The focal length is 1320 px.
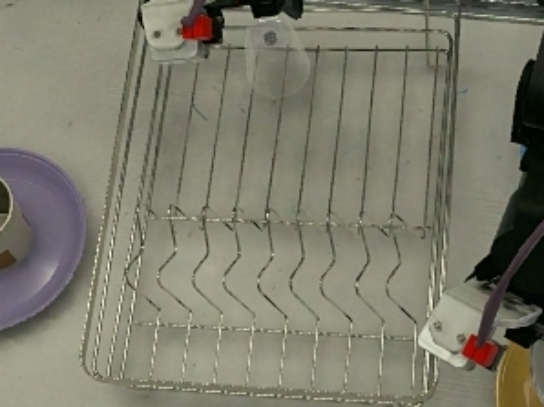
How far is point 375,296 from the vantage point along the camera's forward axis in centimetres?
121.3

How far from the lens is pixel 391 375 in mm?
1178

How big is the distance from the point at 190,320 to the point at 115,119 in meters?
0.249

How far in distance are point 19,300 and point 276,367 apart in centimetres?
26.1

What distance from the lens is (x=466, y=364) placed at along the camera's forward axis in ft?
3.052

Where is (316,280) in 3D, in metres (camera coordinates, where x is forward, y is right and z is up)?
(1.229, 0.042, -0.071)

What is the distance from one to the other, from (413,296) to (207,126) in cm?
27.5

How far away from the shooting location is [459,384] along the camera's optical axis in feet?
3.824

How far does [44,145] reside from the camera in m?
1.336

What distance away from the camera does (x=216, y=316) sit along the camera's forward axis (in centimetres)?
122.8

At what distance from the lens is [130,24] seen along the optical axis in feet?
4.541

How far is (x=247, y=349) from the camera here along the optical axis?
120.9cm

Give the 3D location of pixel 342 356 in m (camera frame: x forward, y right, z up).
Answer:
(1.192, 0.064, -0.139)

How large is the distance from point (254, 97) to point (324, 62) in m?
0.078
